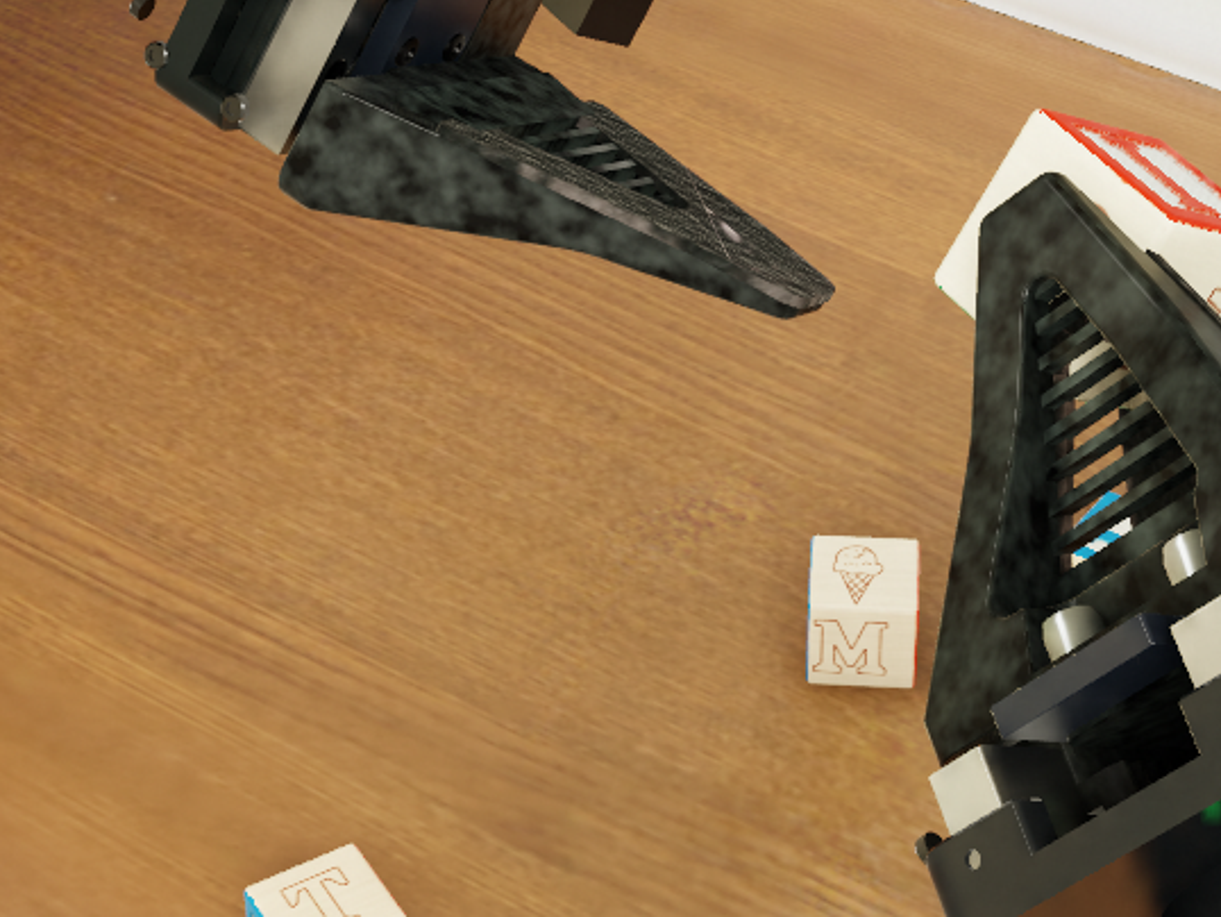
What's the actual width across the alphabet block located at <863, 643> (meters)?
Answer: I'd estimate 0.030 m.
